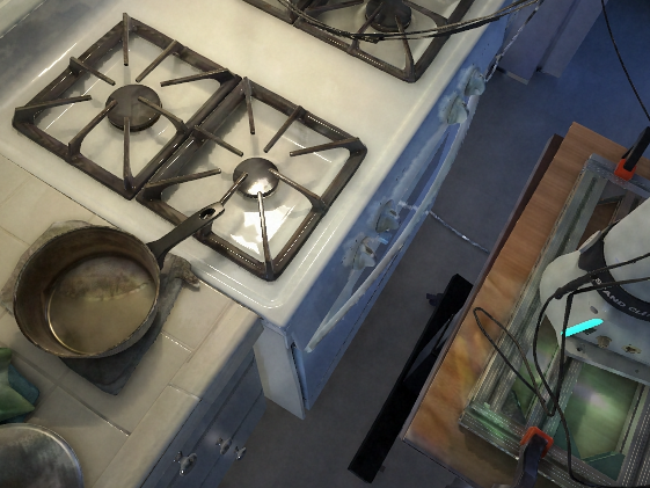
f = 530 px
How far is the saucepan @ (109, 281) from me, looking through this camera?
Approx. 2.2 feet.
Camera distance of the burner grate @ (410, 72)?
Approx. 2.8 feet.
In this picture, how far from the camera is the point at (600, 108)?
Approx. 6.7 feet.
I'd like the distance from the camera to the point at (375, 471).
Approx. 4.4 feet.
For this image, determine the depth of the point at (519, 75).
Approx. 6.7 feet.
